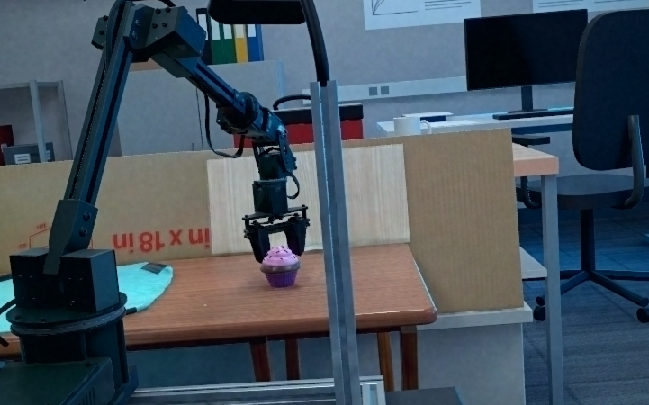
Query: From where the camera stands, is point <97, 291> or point <176, 181> closer?
Result: Closer: point <97, 291>
Query: Compare the depth of point <253, 107> and point <618, 148>; which is closer to the camera?
Result: Point <253, 107>, it seems.
Query: Depth-wise, which is further back, point <635, 141> or point <76, 211>?
Result: That would be point <635, 141>.
Query: Has point <130, 319> got more than 50 cm of space between it and the camera? Yes or no?
Result: yes
Query: Roughly how far is point <635, 141> from point <618, 148> in the actual scene?
Result: My estimate is 6.3 cm.
Query: How long would a straight line from point <253, 107> to point <130, 319> be?
Result: The distance is about 28.8 cm.
